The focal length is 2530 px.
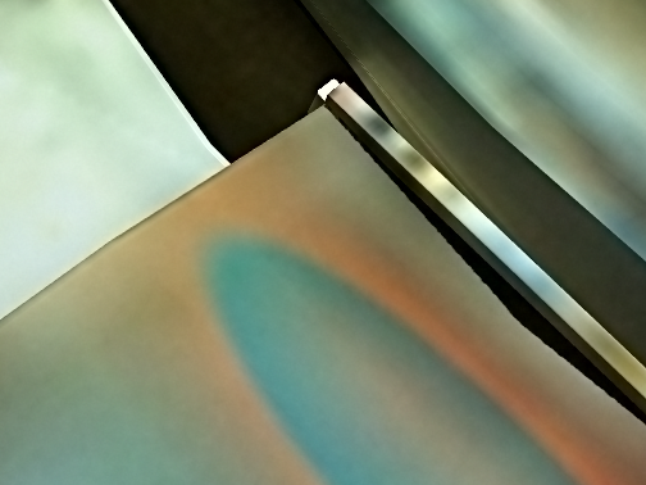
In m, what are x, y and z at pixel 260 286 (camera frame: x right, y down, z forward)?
(-0.006, 0.004, 0.233)

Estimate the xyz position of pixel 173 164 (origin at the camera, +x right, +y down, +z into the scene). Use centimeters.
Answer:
(-1.7, -0.9, 28.7)

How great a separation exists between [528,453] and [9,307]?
7.7 cm

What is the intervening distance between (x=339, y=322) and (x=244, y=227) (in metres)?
0.013

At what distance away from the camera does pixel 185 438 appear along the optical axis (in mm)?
221

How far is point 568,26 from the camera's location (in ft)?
0.888

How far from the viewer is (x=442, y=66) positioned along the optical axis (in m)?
0.272

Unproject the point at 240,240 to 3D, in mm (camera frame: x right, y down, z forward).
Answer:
(-8, 0, 235)

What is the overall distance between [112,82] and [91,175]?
0.46 inches

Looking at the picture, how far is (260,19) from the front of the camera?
32.1 cm

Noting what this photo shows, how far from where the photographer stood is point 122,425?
0.220 m

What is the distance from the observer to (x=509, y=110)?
270 mm

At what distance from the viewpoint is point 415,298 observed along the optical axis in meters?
0.235

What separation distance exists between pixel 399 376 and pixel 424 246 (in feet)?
0.049

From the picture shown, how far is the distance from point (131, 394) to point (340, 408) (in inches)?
0.75

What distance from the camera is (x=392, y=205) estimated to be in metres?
0.241

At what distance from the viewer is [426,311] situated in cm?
23.5

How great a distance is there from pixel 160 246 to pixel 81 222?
0.170 ft
